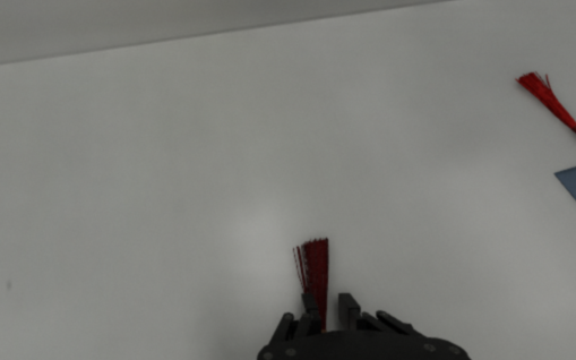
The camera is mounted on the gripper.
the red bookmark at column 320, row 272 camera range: 20 centimetres
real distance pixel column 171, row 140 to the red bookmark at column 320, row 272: 17 centimetres
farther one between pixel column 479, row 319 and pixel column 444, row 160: pixel column 444, row 160
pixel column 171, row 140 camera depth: 25 centimetres
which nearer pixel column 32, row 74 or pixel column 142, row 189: pixel column 142, row 189
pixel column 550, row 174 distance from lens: 26 centimetres
